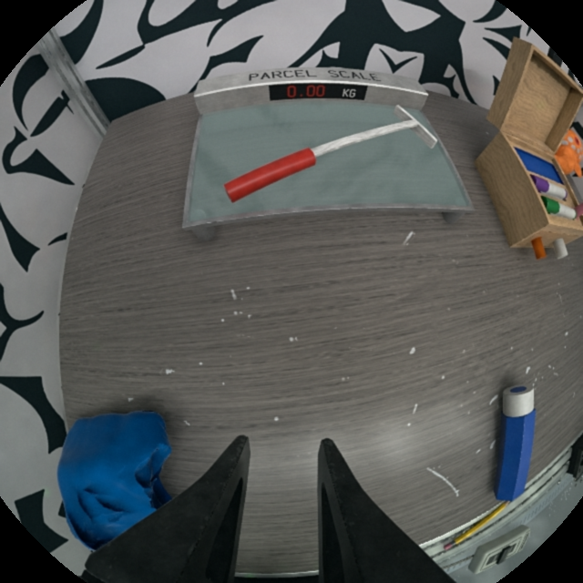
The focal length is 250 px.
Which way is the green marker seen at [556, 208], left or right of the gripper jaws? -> Right
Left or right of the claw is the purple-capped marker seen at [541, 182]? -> Right
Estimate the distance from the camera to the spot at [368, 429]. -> About 19 cm
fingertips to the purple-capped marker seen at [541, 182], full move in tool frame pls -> 32 cm right; 17 cm up; 15 cm forward
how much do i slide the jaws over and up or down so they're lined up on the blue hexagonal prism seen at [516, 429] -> 25 cm right; 10 cm down
